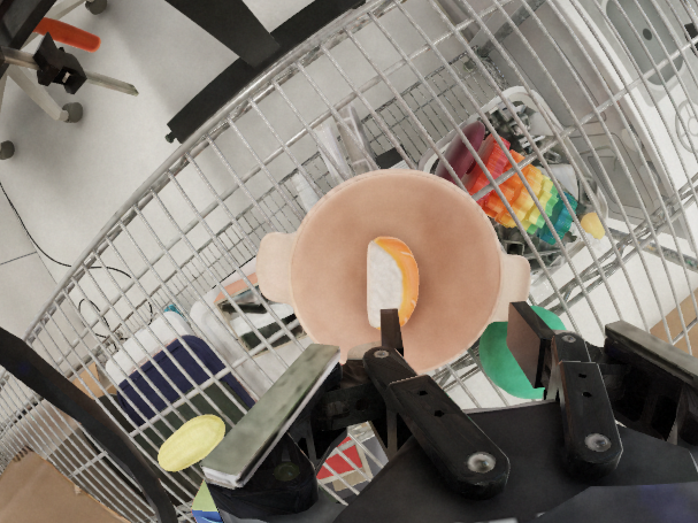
In camera coordinates, the office chair @ (67, 114) has a depth of 0.890 meters.
The photo places the surface at (290, 40) at a depth of 0.805 meters.
From the lens, the surface at (652, 216) is about 0.265 meters away.
